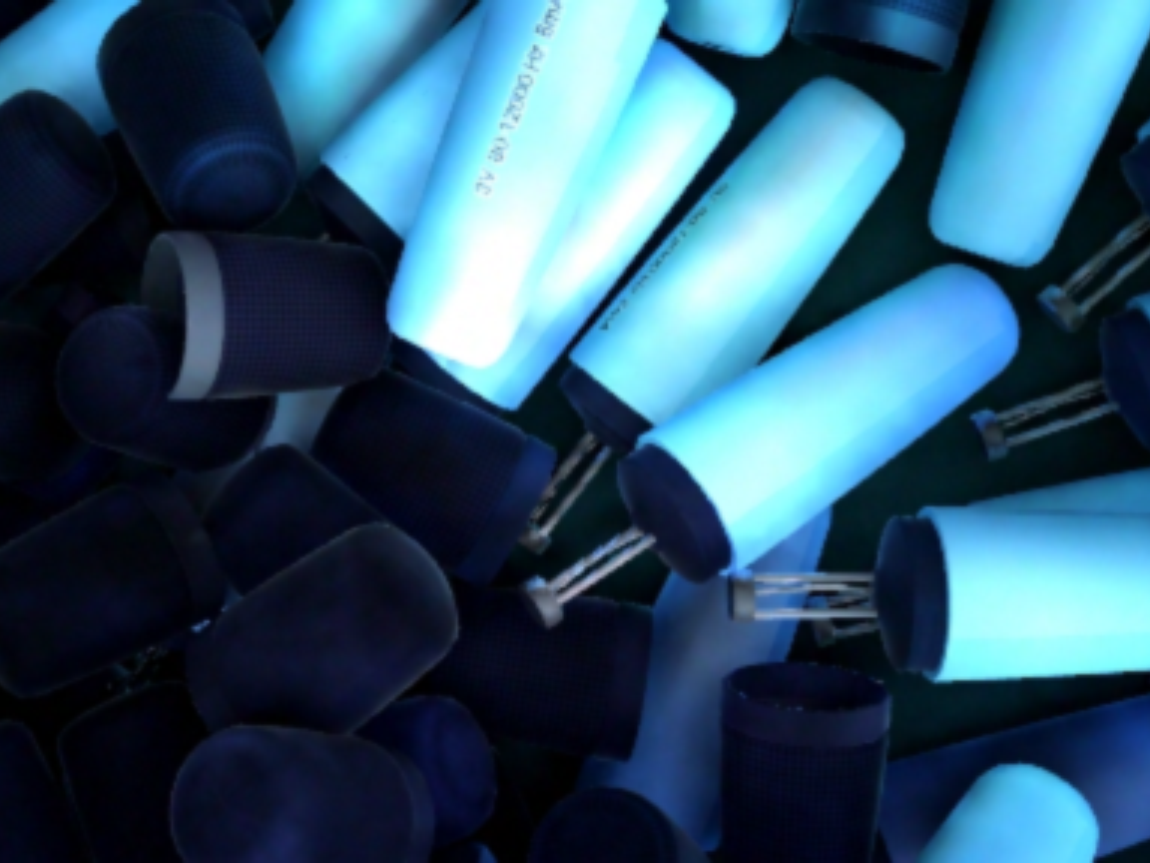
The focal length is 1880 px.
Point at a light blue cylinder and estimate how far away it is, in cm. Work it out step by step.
Location: (971, 612)
Endpoints: (953, 507), (953, 680)
Apparent size = 680 - 507 = 173 px
Physical size ≈ 3.5 cm
Distance = focal length * physical size / apparent size = 1880 * 3.5 / 173 = 38.0 cm
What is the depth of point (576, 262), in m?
0.417
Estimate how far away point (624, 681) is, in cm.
41.2
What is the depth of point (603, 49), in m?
0.387
